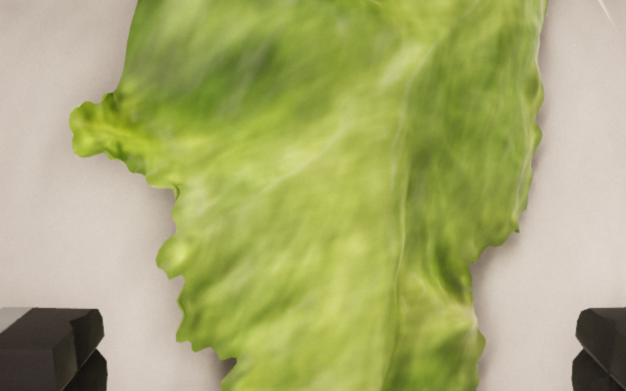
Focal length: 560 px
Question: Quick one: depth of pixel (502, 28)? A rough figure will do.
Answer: 10 cm

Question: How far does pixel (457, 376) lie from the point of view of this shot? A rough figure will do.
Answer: 12 cm

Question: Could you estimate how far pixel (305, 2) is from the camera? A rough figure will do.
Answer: 9 cm

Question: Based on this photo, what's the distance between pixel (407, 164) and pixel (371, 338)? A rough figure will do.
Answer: 3 cm

